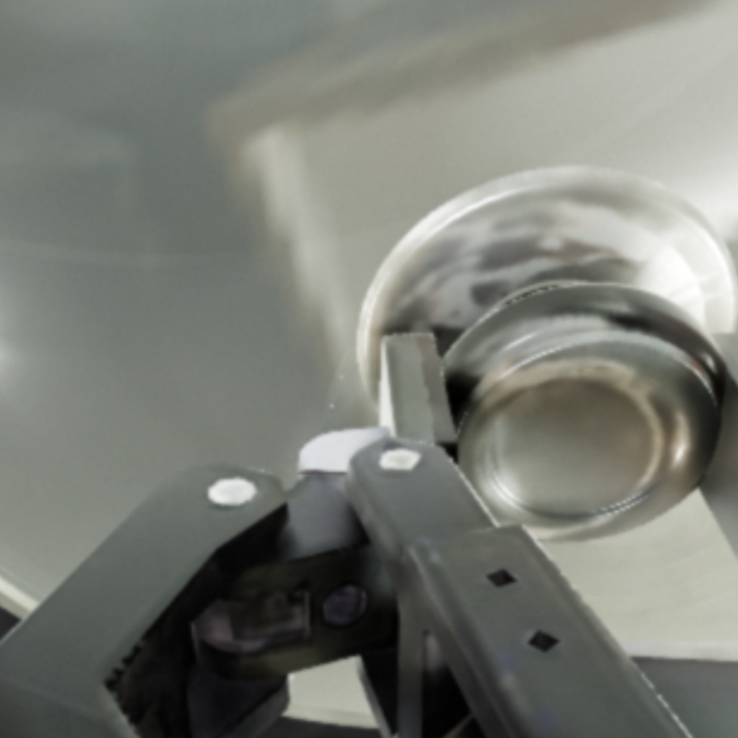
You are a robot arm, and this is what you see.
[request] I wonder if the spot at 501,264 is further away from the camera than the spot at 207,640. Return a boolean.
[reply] true
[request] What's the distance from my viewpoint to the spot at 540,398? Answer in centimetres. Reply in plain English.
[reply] The distance between the lens and the spot at 540,398 is 15.1 centimeters.
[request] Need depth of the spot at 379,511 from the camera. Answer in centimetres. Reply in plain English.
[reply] The z-distance from the camera to the spot at 379,511 is 11.4 centimeters.
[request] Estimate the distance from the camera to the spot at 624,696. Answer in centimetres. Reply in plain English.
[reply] The depth of the spot at 624,696 is 8.2 centimeters.
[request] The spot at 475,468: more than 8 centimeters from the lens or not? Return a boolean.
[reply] true
